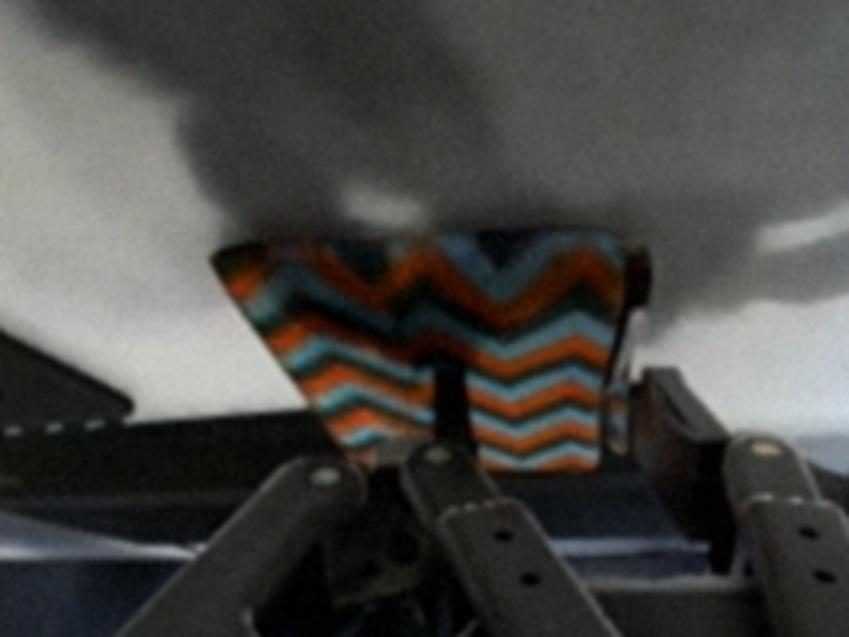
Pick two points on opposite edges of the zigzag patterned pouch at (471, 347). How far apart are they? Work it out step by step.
Physical span ≈ 7.9 cm
Opposite edges: (266, 347), (632, 347)
Span in pixels = 632 - 266 = 366 px
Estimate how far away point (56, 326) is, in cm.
19.7
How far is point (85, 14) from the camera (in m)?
0.101
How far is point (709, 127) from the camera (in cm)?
11.6
